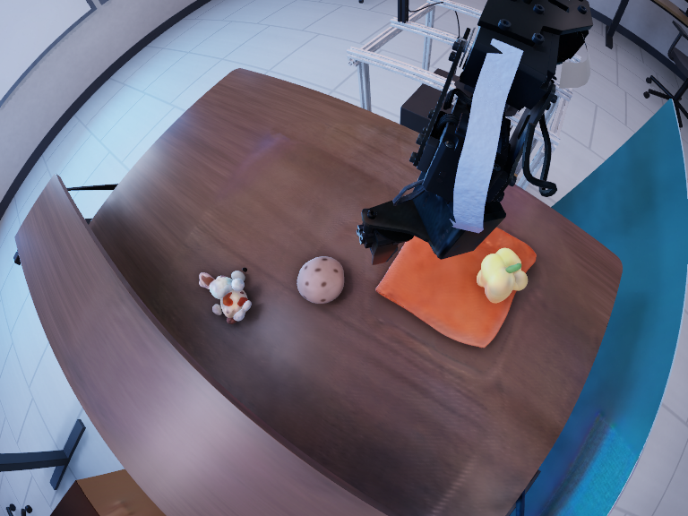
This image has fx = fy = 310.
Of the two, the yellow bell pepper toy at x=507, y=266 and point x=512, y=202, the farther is point x=512, y=202.
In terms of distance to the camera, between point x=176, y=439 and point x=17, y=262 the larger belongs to point x=17, y=262.
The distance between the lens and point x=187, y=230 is 413 mm.
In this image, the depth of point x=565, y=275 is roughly 332 mm.
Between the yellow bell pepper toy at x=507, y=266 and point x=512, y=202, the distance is 143 mm.
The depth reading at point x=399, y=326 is 337 mm.
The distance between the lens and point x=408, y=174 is 406 mm.
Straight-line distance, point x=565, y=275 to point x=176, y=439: 463 mm.
